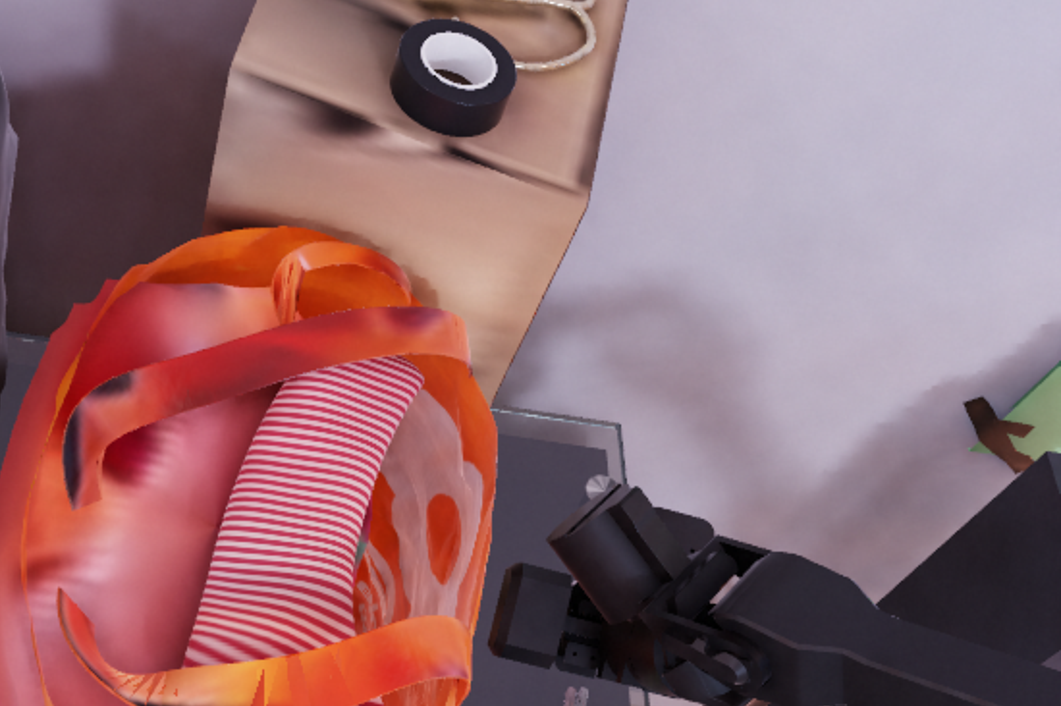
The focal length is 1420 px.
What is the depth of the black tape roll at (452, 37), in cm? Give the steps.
Actual span ≈ 5.4 cm
Edge pixels: (395, 58), (510, 97)
Apparent span = sqrt((510 - 395)^2 + (97 - 58)^2) = 121 px
Distance = focal length * actual span / apparent span = 1420 * 5.4 / 121 = 63.4 cm
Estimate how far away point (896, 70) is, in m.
0.856
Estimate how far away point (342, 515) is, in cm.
61.3
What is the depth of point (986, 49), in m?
0.844
